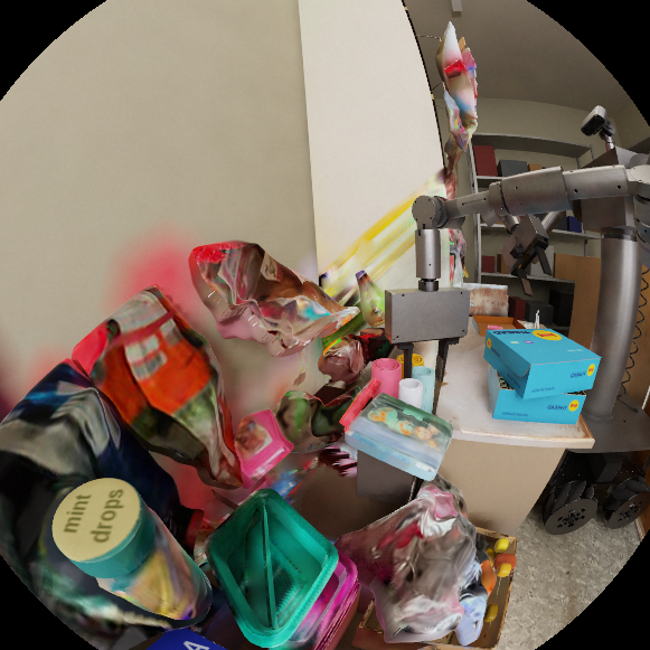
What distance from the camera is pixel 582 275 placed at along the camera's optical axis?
1095mm

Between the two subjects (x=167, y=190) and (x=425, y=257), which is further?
(x=425, y=257)

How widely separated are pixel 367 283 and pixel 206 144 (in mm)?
464

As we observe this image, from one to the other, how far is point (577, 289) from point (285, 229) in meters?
1.80

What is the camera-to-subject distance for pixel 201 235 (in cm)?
39.3

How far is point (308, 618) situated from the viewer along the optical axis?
0.16m

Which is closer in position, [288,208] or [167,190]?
[167,190]

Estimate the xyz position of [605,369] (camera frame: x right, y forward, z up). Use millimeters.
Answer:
(863, 489, -132)

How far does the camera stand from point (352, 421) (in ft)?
1.19

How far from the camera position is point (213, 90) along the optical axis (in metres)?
0.34

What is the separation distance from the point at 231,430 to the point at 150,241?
1.028ft

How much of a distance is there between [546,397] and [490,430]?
0.12m

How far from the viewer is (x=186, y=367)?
0.31m

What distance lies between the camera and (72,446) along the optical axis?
0.429 ft

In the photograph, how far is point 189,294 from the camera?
1.261 feet

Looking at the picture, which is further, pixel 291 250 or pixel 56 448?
pixel 291 250

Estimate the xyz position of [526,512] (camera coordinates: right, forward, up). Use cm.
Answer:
(44.0, 36.1, -40.2)
